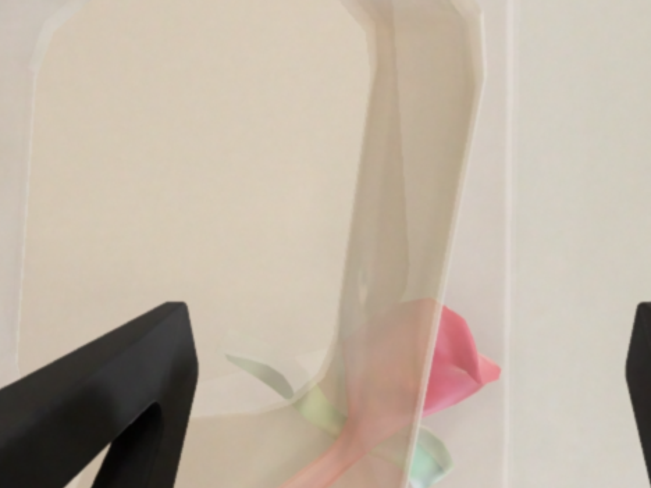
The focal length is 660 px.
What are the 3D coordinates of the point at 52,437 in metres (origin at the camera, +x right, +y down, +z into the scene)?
(-0.025, 0.018, 0.068)

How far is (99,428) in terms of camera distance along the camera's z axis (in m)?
0.077

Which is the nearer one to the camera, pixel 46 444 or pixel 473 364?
pixel 46 444

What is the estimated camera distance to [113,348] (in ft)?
0.266

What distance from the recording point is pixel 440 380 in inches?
6.12

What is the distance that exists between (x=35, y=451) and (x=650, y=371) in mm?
75

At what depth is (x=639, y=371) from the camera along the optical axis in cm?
9.3

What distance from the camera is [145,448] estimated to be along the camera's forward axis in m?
0.092

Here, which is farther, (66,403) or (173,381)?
(173,381)

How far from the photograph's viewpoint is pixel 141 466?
0.091 m

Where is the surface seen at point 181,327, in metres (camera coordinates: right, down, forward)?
(-0.020, 0.012, 0.100)

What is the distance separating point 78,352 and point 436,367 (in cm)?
8.9

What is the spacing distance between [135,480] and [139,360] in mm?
16

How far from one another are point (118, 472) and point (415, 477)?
105 millimetres

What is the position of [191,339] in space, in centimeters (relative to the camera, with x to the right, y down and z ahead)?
(-2.0, 1.4, 10.4)

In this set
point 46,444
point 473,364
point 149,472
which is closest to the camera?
point 46,444

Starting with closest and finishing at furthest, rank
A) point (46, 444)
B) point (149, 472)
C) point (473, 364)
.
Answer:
point (46, 444)
point (149, 472)
point (473, 364)

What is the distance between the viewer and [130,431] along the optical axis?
3.68 inches

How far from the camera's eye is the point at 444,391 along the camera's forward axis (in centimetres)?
15.9

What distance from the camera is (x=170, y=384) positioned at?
96mm

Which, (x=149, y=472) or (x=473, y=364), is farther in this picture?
(x=473, y=364)
